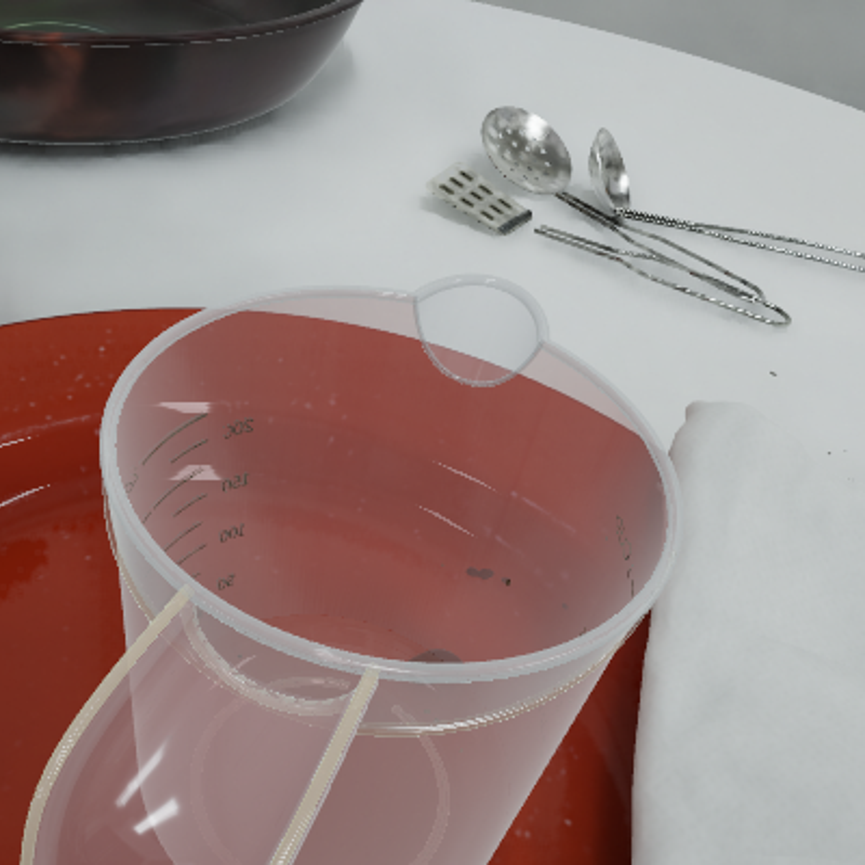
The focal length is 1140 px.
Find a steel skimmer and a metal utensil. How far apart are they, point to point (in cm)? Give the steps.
Steel skimmer: pixel (539, 132), depth ≈ 50.3 cm
Metal utensil: pixel (496, 217), depth ≈ 45.4 cm
Offset in the image plane ≈ 5.3 cm
Depth offset = 50.3 - 45.4 = 4.9 cm
Straight-line distance = √(offset in the image plane² + depth offset²) = √(5.3² + 4.9²) = 7.2 cm
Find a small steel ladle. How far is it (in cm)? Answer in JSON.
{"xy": [606, 167], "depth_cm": 48.3}
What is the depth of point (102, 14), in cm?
60.2
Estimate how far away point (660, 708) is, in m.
0.210
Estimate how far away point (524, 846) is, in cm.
21.3
